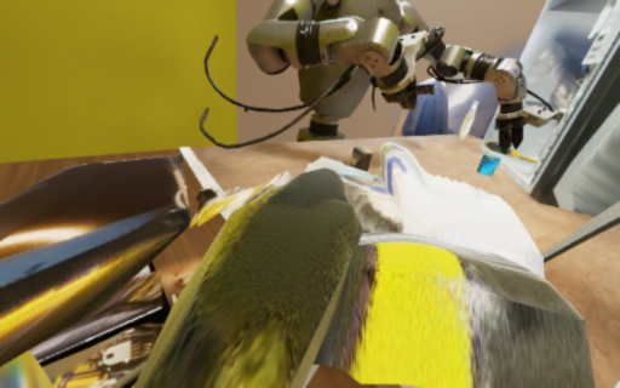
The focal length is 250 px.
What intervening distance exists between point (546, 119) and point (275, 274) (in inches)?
32.22

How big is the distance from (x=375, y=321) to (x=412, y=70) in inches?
16.51

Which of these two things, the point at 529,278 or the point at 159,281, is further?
the point at 159,281

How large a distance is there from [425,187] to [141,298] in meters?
0.653

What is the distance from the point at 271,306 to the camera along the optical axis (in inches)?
2.59

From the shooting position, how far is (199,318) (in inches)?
2.50

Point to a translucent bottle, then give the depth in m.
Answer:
[465,124], 0.859 m

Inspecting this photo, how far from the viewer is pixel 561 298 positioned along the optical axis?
0.298 ft

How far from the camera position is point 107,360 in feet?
1.774

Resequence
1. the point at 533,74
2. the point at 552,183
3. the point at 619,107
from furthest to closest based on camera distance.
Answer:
1. the point at 533,74
2. the point at 552,183
3. the point at 619,107

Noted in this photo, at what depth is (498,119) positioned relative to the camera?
0.696m

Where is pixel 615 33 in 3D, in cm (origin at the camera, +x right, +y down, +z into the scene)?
(48.1, -25.2, 38.7)

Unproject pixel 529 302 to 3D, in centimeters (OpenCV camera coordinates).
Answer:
(7.8, 3.8, 8.7)

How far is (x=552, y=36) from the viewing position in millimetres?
643

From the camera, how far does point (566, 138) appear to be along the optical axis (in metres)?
0.402

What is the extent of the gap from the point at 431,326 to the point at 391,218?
87 mm

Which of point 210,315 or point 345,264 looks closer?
point 210,315

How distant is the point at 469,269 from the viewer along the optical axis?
0.092 m
